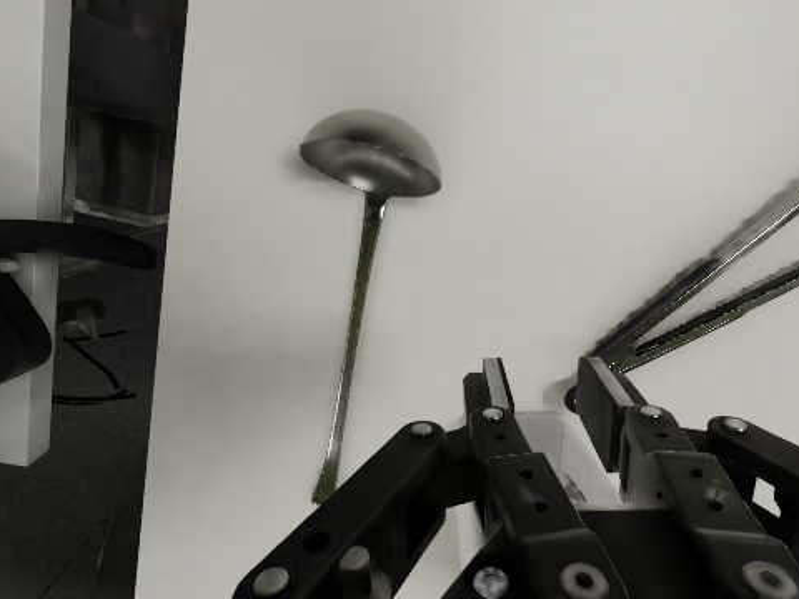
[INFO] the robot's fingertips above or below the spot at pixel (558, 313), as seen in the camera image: Below
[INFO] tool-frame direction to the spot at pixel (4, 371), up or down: Down
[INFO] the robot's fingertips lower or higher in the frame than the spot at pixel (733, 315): Lower
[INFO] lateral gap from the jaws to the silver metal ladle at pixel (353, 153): Left: 99 mm
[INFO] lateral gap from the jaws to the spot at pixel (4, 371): Left: 309 mm
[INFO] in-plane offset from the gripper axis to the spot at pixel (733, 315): Right: 191 mm / down: 38 mm
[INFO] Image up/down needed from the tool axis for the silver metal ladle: Up
